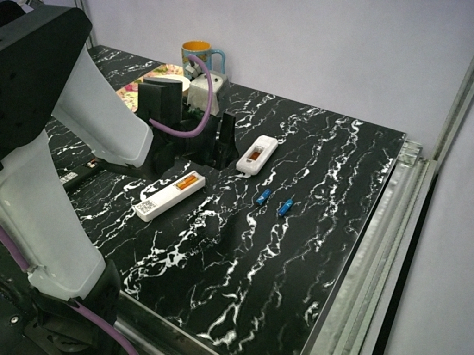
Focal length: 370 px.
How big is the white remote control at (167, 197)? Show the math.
True size ≈ 15.3 cm
Edges: (138, 215), (203, 176)
Apparent size = √((203 − 138)² + (215 − 176)²) = 76 px
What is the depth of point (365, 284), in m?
0.608
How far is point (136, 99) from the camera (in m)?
1.027
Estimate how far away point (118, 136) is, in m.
0.397
